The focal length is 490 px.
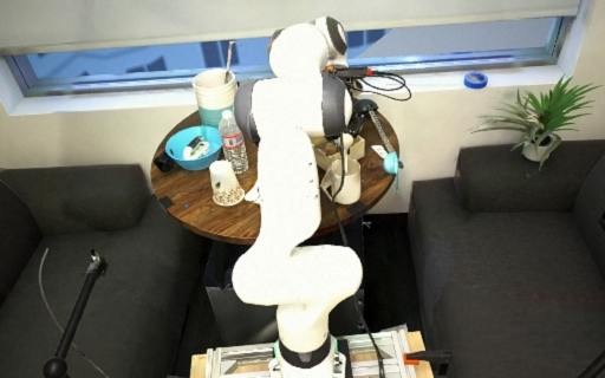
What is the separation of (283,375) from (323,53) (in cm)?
69.4

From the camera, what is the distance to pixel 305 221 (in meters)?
0.87

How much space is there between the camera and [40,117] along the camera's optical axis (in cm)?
223.2

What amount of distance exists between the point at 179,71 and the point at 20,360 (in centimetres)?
139.8

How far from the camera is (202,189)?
1.42m

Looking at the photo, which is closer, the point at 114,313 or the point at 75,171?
the point at 114,313

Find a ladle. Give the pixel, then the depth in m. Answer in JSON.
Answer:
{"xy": [365, 104], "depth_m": 1.567}

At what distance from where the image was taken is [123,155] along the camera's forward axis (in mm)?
2366

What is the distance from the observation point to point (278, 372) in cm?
117.1

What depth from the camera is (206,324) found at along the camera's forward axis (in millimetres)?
2281

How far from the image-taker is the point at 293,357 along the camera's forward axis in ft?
3.51

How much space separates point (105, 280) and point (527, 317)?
5.390 ft

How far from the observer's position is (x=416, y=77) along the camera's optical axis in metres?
2.19

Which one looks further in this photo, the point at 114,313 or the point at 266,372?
the point at 114,313

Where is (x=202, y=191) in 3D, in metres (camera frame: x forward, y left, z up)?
(1.411, 0.286, -0.008)

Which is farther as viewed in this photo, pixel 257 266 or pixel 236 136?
pixel 236 136

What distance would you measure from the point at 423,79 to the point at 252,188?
44.26 inches

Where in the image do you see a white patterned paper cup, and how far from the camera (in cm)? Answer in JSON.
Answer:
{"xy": [222, 194], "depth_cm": 133.3}

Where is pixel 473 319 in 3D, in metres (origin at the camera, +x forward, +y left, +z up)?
(1.776, -0.616, -0.471)

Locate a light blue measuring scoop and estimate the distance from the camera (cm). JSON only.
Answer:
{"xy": [389, 163], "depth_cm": 137.0}

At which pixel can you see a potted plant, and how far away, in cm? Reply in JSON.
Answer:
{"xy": [553, 105], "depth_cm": 198.8}
